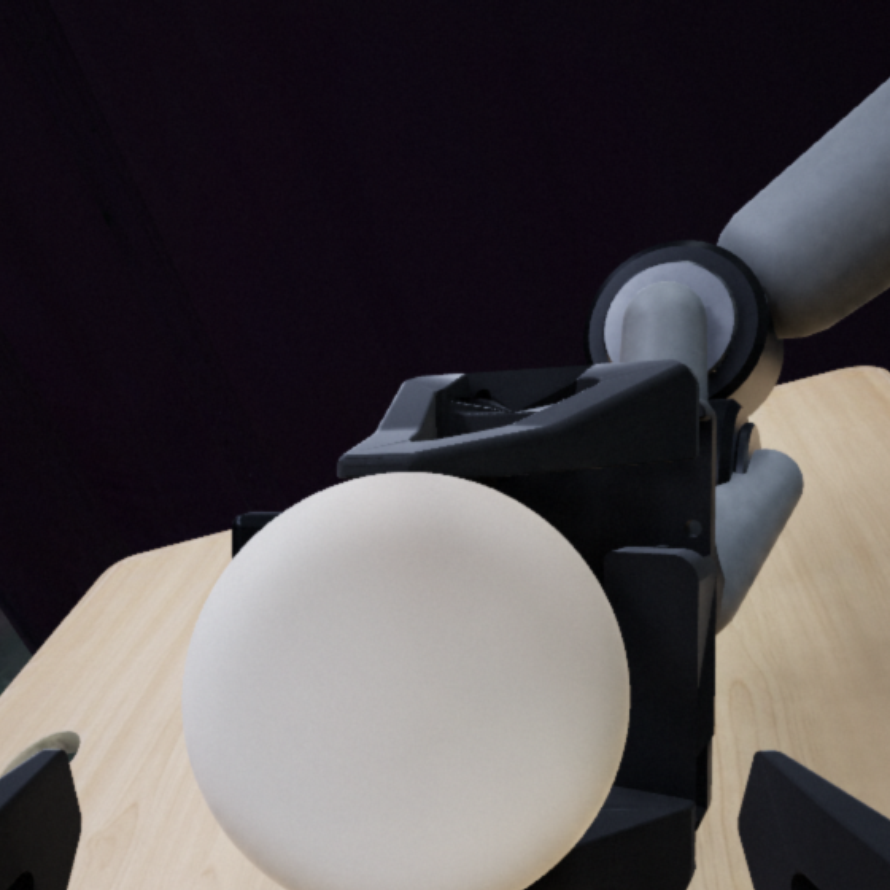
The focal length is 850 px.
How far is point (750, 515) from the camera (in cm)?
25.5
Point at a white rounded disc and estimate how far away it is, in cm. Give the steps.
Position in the image: (379, 739)
Edge pixels: (246, 858), (565, 539)
Size in the image = sqrt((565 - 246)**2 + (858 - 539)**2) = 451 px
True size ~ 6.2 cm
Distance = focal length * true size / size in the image = 850 * 6.2 / 451 = 11.7 cm
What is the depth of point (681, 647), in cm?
17.9
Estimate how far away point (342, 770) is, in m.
0.115
